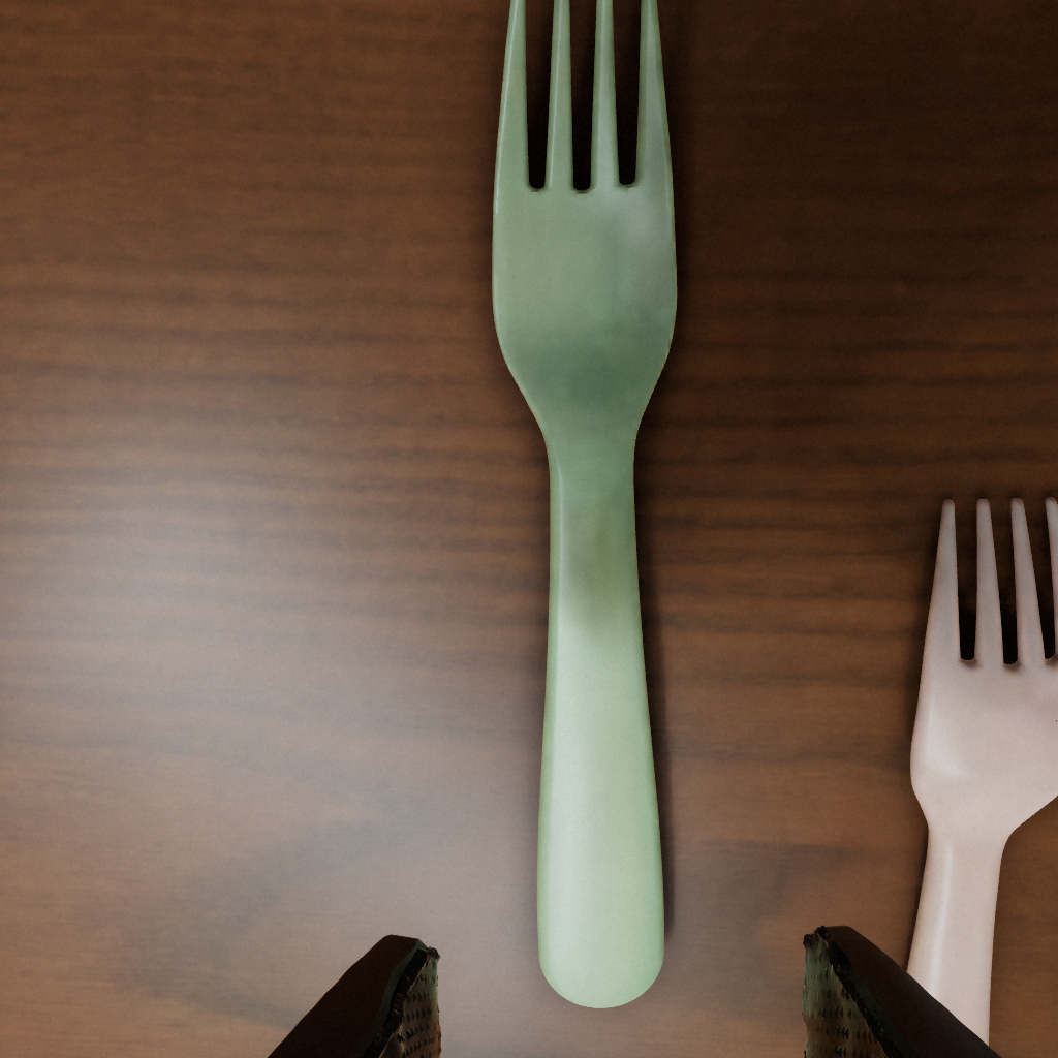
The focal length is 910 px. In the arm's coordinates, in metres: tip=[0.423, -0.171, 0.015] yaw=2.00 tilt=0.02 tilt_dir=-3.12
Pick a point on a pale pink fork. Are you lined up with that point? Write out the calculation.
Pale pink fork: at (1005, 723)
Where the gripper would land: (596, 736)
Gap right in the image: about 0.062 m
Gap up in the image: about 0.003 m
Image right, in the arm's axes = (cos(yaw), sin(yaw)) = (cos(2.00), sin(2.00)) = (-0.416, 0.909)
Image up, in the arm's axes = (-sin(yaw), cos(yaw)) = (-0.909, -0.416)
Move = gap right * image right + gap up * image up = 0.062 * (-0.416, 0.909) + 0.003 * (-0.909, -0.416) = (-0.029, 0.055) m
Goal = tip + move = (0.423, -0.171) + (-0.029, 0.055) = (0.394, -0.116) m
Length of the move = sqrt((-0.029)^2 + 0.055^2) = 0.062 m
Lined up (within 0.02 m)? 0.062 >= 0.02, so no
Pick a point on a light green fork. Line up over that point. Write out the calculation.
Light green fork: at (553, 298)
Where the gripper would land: (596, 736)
Gap right in the image: about -0.004 m
Gap up in the image: about 0.067 m
Image right, in the arm's axes = (cos(yaw), sin(yaw)) = (cos(2.00), sin(2.00)) = (-0.416, 0.909)
Image up, in the arm's axes = (-sin(yaw), cos(yaw)) = (-0.909, -0.416)
Move = gap right * image right + gap up * image up = -0.004 * (-0.416, 0.909) + 0.067 * (-0.909, -0.416) = (-0.059, -0.032) m
Goal = tip + move = (0.423, -0.171) + (-0.059, -0.032) = (0.364, -0.203) m
Length of the move = sqrt((-0.059)^2 + (-0.032)^2) = 0.067 m
Lined up before the move (within 0.02 m)? 0.067 >= 0.02, so no
